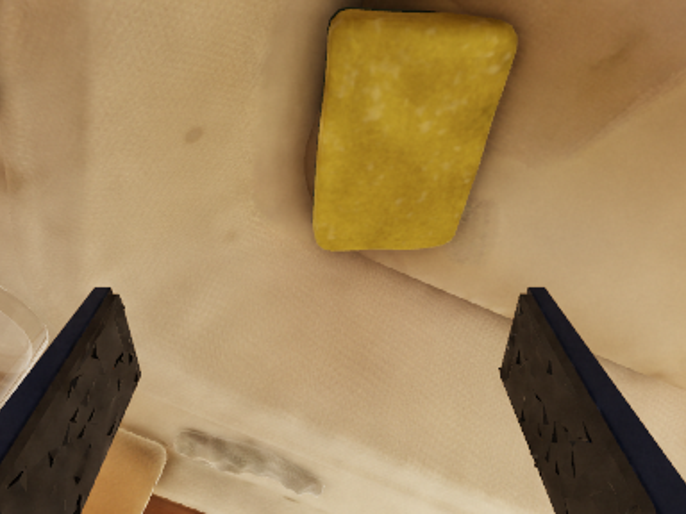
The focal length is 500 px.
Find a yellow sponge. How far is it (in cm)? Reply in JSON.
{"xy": [409, 102], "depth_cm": 20.8}
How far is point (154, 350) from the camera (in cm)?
24.8
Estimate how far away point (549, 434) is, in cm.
9.4
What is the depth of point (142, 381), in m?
0.258
